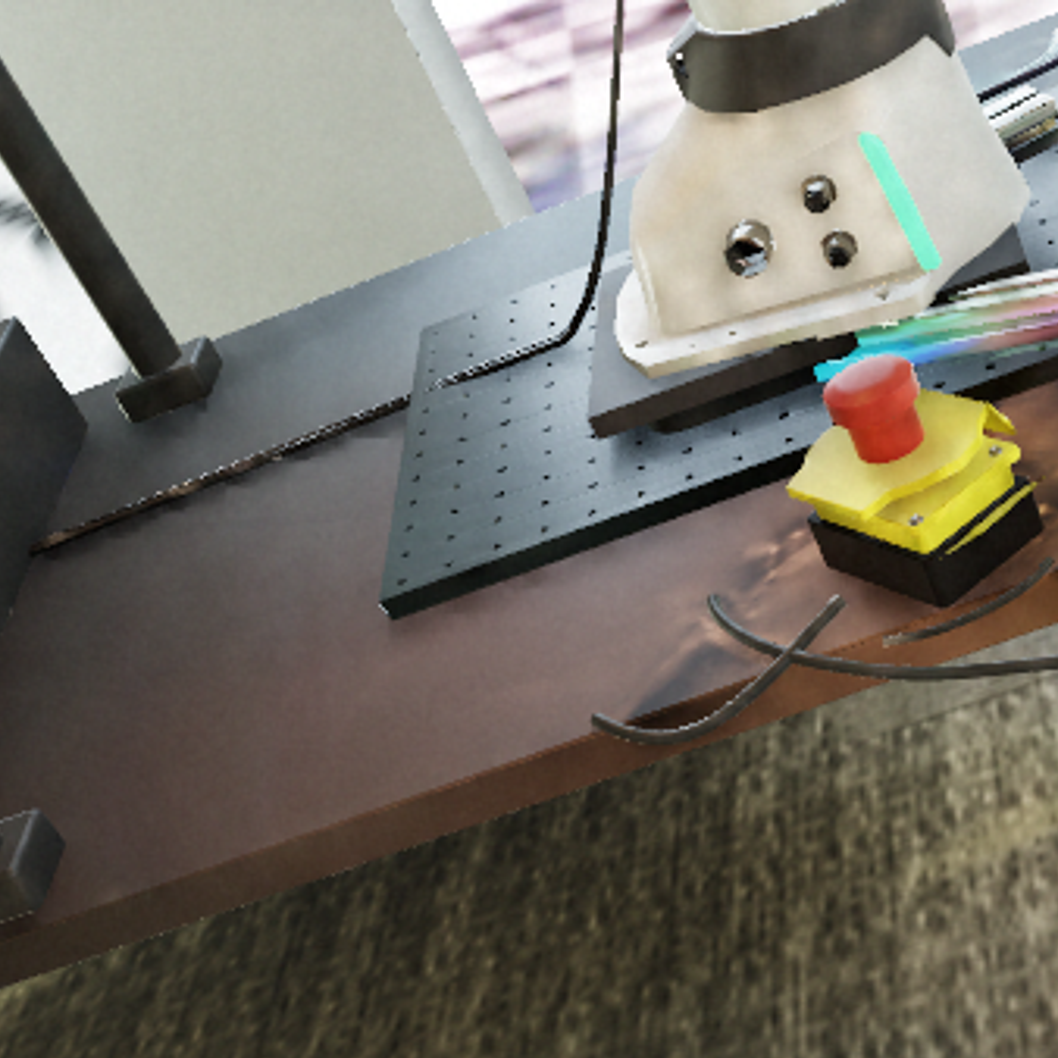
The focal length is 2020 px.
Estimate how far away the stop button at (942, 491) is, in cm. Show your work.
Actual span ≈ 10.4 cm
Opposite edges: (814, 442), (1041, 530)
Apparent span = √((1041 - 814)² + (530 - 442)²) = 243 px
Depth = focal length × actual span / apparent span = 2020 × 10.4 / 243 = 86.5 cm
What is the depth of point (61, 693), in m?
1.055
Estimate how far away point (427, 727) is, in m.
0.904
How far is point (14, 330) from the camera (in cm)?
127.4
